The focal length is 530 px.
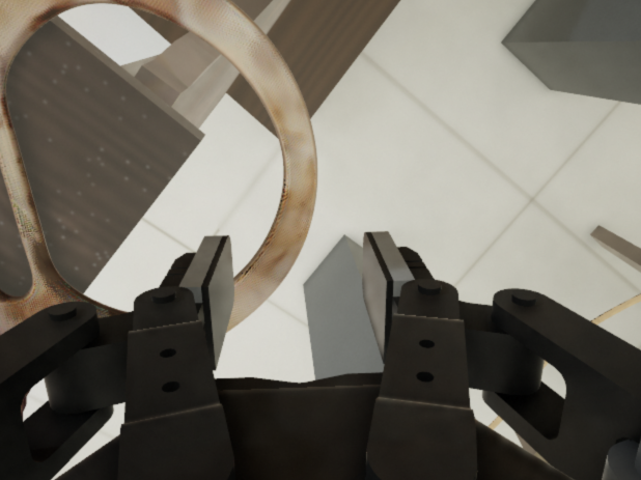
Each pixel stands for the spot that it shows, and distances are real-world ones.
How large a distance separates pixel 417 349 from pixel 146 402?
0.040m

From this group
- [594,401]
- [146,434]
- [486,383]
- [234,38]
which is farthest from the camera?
[234,38]

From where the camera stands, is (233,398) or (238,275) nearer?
(233,398)

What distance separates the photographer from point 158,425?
0.063 metres

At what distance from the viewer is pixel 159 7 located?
0.175 metres

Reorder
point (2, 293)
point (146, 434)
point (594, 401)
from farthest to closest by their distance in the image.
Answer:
point (2, 293), point (594, 401), point (146, 434)

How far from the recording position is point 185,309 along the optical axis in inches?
4.16

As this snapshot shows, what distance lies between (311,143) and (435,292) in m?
0.102

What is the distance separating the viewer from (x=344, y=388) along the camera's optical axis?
0.083 meters

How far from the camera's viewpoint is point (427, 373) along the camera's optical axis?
0.251ft

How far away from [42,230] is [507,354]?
0.173m

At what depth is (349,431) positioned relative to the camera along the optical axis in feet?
0.241

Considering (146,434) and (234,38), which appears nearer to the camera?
(146,434)

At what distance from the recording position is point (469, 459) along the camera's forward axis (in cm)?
5.7

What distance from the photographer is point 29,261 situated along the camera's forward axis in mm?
201

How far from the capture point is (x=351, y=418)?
0.076 meters

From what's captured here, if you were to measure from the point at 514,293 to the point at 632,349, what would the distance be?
0.023m

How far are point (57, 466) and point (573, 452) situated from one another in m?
0.093

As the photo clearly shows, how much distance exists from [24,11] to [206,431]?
0.168 metres

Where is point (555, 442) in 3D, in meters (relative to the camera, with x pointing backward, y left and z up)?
(-0.096, -0.043, -0.037)

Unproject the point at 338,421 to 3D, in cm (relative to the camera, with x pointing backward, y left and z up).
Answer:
(-7.6, -0.3, -2.6)

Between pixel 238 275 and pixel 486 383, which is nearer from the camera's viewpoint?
pixel 486 383

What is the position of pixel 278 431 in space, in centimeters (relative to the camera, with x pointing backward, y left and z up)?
(-7.4, 0.6, -2.7)
